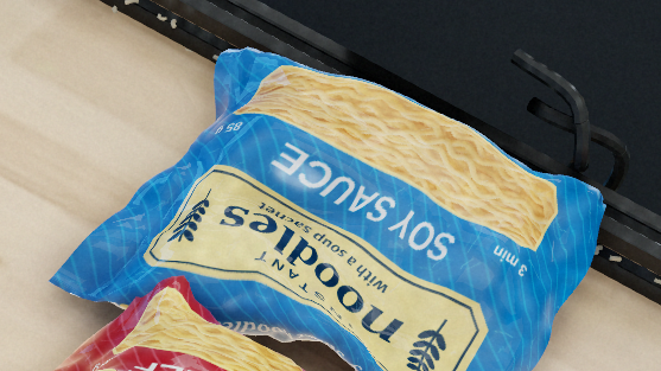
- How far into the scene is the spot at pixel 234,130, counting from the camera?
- About 55.8 cm.
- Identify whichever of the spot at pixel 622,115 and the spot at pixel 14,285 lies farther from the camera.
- It would be the spot at pixel 622,115.
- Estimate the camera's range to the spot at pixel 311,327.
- Its depth is about 51.1 cm.
